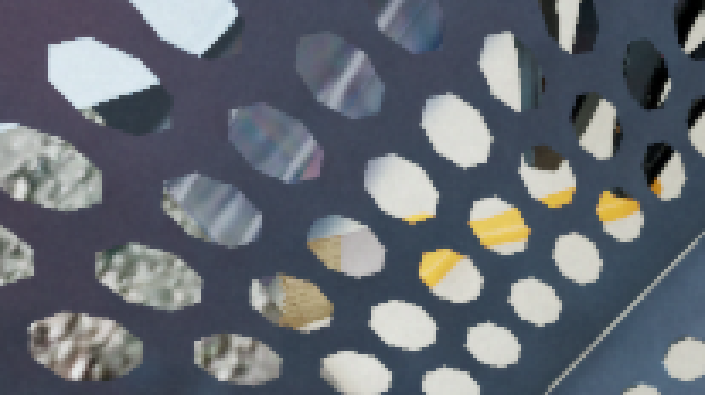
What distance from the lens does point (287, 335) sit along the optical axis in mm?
227

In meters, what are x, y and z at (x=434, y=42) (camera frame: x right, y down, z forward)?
(0.031, -0.058, 0.376)

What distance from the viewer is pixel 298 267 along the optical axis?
218 mm

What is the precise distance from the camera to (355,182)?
0.699 feet

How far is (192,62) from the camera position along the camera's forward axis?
0.590 feet

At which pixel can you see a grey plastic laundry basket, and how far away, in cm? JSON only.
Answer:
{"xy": [618, 311], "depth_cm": 29.1}

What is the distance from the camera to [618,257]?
27.6 centimetres

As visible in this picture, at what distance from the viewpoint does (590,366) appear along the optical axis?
0.288 meters

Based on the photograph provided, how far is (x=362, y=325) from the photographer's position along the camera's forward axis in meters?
0.238

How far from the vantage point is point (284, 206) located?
0.207 meters

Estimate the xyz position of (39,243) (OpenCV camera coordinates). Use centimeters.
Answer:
(-5.7, 0.9, 18.3)
